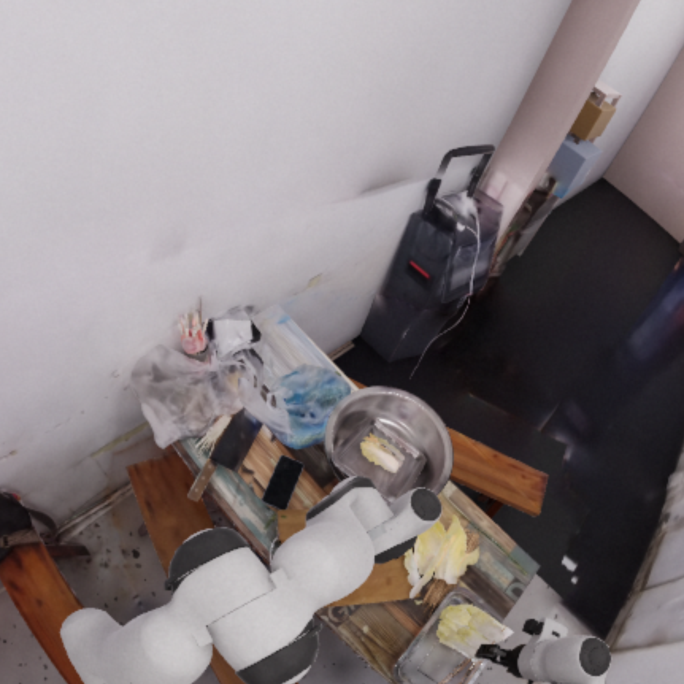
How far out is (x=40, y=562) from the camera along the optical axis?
104.0 centimetres

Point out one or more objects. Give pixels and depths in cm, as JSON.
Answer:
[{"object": "clear plastic bag", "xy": [173, 415], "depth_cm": 109.4}, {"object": "black handbag", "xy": [16, 522], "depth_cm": 104.7}]

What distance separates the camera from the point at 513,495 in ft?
5.148

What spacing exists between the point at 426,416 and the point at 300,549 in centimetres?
84.1

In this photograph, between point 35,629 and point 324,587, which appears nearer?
point 324,587

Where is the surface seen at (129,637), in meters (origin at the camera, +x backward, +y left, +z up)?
(-0.406, 0.249, -0.344)

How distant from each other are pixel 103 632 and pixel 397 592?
0.737 m

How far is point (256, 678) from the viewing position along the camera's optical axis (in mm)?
395

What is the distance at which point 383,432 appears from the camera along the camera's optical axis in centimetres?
130.3

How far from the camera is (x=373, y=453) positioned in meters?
1.164

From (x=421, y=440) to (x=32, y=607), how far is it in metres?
1.303

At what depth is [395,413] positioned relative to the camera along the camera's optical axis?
4.370 feet

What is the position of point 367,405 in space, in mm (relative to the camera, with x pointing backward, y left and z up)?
(-1300, -73, -185)

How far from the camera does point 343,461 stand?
3.688 ft

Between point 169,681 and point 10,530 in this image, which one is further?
point 10,530

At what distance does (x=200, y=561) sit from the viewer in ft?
1.498

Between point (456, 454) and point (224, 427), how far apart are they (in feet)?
2.909
